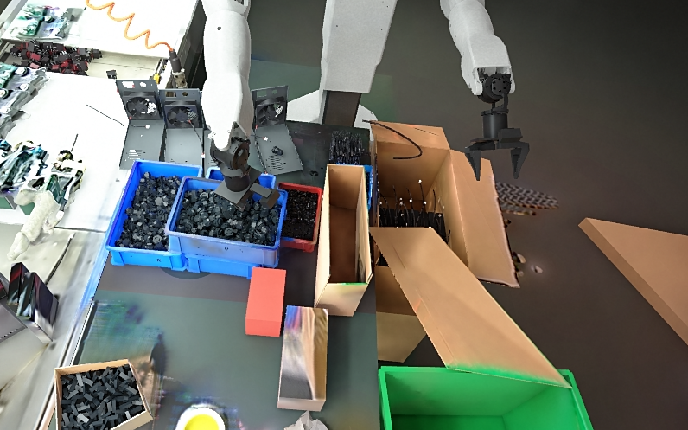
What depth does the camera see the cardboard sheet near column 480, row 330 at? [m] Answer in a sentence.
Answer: The camera is 1.216 m from the cardboard sheet near column 480, row 330.
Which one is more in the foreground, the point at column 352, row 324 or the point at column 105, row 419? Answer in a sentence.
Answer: The closer one is the point at column 105, row 419.
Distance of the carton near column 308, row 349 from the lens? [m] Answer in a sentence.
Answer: Its depth is about 1.046 m.
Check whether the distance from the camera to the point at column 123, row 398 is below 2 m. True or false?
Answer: True
